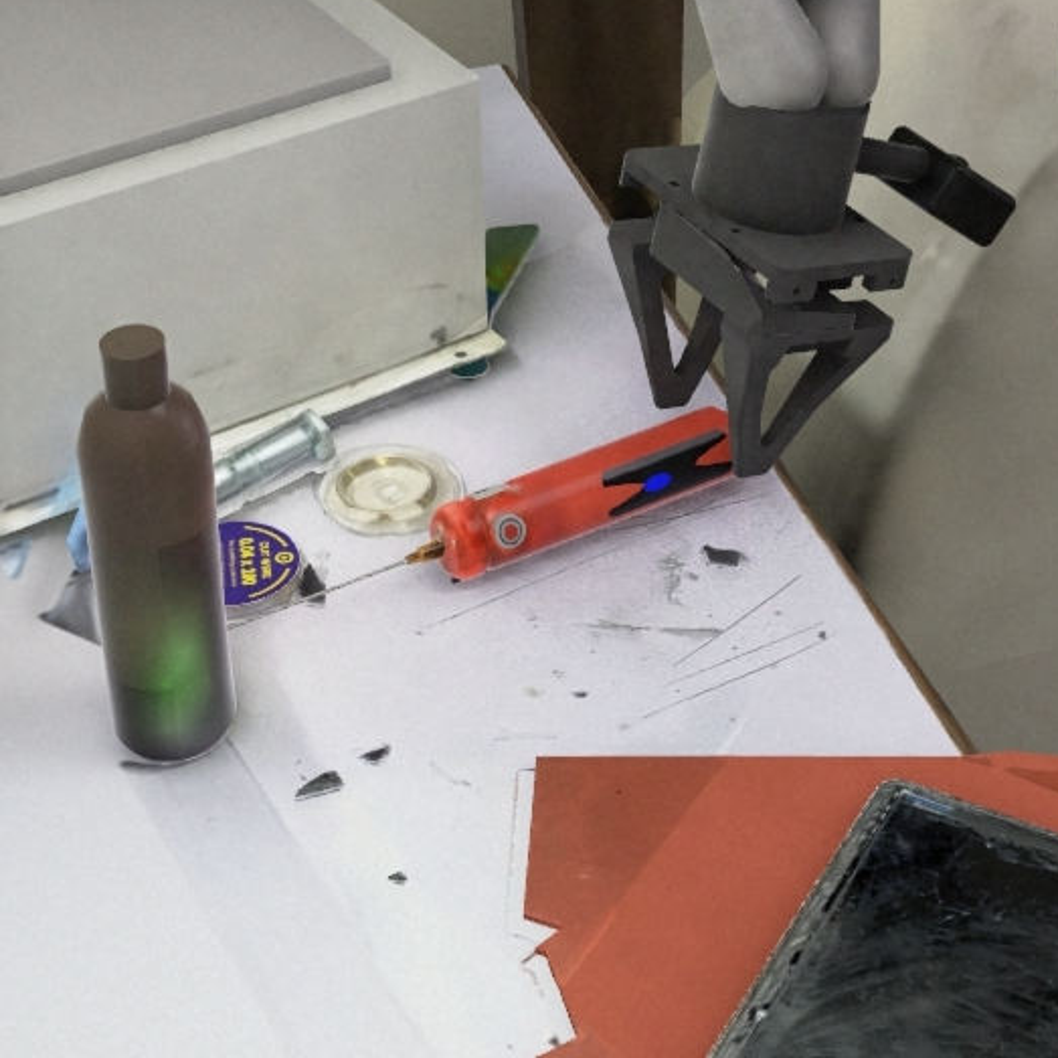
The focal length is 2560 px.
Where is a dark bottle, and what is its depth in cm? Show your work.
Pixel: (152, 660)
Opposite edges: (89, 550), (218, 534)
Size in the image = √((218 − 89)² + (550 − 534)²) = 130 px
Real size ≈ 4.1 cm
Depth = focal length × real size ÷ size in the image = 2560 × 4.1 ÷ 130 = 80.7 cm
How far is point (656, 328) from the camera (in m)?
0.98
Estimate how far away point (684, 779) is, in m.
0.85
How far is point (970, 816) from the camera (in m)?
0.82
